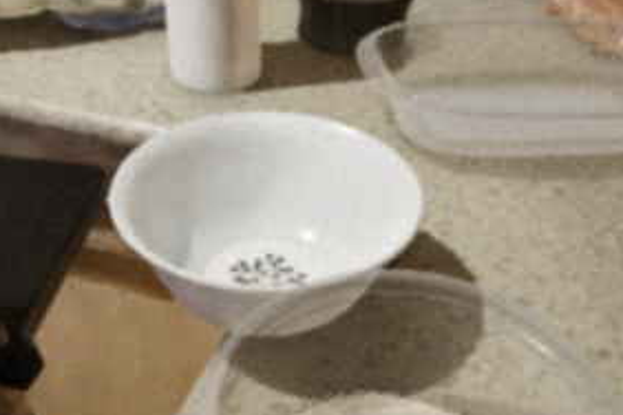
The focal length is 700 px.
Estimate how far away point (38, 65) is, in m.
0.581
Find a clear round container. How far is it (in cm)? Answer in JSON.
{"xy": [317, 354], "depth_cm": 28.6}
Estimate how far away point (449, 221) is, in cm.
42.8
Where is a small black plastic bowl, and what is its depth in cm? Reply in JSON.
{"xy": [339, 7], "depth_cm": 57.8}
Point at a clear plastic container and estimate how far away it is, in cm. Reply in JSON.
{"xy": [619, 80], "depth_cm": 56.6}
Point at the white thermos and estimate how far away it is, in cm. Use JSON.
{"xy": [202, 34], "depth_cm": 51.8}
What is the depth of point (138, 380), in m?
0.761
